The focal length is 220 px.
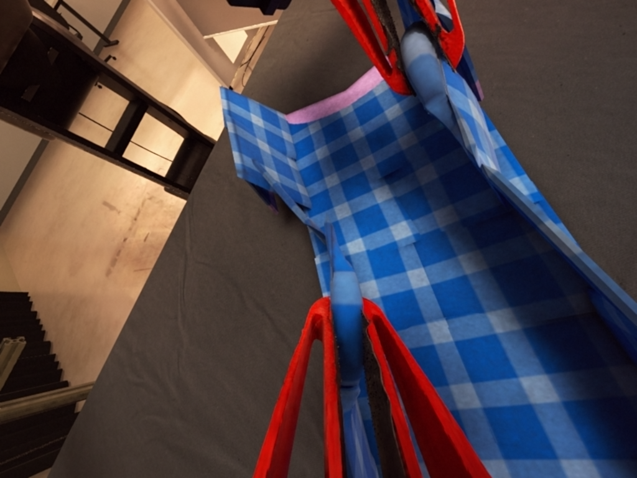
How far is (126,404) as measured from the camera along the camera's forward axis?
0.893 feet

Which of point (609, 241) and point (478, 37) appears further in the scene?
point (478, 37)

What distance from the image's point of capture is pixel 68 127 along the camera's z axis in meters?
0.422

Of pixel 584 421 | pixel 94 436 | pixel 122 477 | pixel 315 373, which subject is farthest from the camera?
pixel 94 436

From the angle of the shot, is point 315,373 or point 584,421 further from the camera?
point 315,373

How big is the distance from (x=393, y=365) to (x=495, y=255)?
128 mm

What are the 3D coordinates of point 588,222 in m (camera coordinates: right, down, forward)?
(0.179, -0.011, 0.144)

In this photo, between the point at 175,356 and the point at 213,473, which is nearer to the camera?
the point at 213,473

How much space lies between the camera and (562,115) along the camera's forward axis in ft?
0.542

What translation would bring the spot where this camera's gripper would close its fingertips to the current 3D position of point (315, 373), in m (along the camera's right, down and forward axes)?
(-0.015, 0.086, 0.094)

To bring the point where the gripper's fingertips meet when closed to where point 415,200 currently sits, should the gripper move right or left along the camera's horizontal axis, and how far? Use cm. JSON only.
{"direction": "right", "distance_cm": 7.0}

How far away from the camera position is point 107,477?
0.255m

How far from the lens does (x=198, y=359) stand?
0.245 meters

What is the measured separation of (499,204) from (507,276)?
0.159ft

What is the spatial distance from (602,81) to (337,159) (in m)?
0.205

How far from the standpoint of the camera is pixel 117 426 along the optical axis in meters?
0.269

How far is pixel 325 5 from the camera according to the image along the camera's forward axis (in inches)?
12.49

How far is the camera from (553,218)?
0.136m

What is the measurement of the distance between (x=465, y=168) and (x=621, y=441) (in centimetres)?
17.2

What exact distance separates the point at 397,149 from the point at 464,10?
0.557 feet

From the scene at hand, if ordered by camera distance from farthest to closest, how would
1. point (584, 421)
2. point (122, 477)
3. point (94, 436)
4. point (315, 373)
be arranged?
point (94, 436) → point (122, 477) → point (315, 373) → point (584, 421)

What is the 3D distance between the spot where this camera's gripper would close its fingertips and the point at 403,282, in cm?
9.4

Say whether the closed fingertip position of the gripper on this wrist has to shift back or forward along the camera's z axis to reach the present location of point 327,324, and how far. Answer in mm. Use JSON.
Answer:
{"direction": "back", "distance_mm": 20}

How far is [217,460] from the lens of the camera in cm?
20.5

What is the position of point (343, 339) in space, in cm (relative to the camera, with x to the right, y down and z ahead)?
(0.9, 3.5, 7.5)

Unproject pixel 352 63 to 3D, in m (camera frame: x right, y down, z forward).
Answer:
(0.041, -0.214, 0.266)

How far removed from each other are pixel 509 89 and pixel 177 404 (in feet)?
1.471
